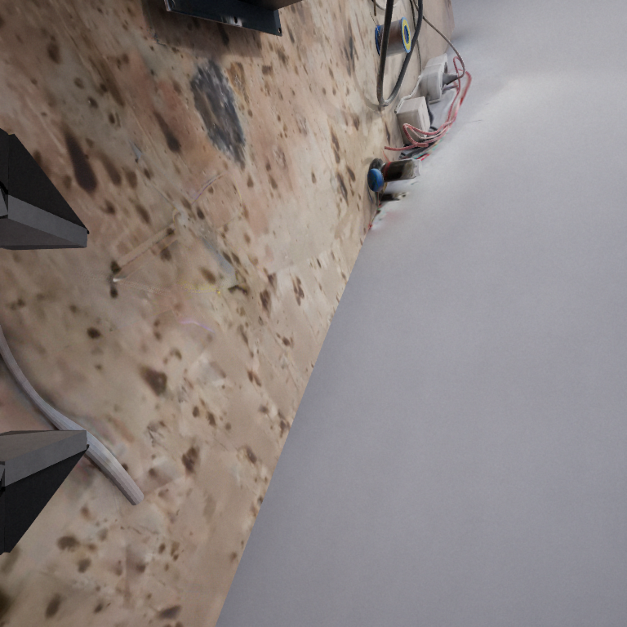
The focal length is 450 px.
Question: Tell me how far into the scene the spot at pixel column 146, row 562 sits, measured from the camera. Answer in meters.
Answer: Roughly 0.289m.

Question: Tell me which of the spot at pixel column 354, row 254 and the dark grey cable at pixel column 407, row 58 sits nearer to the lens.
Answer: I'd say the spot at pixel column 354, row 254.

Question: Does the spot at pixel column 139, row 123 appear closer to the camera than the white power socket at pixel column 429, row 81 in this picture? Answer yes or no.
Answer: Yes.

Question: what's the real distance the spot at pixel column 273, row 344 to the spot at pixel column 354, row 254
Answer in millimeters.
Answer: That's roughly 236mm.

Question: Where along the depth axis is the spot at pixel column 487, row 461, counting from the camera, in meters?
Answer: I'd estimate 0.372m.

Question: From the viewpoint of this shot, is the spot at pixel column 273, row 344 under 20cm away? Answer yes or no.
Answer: No.

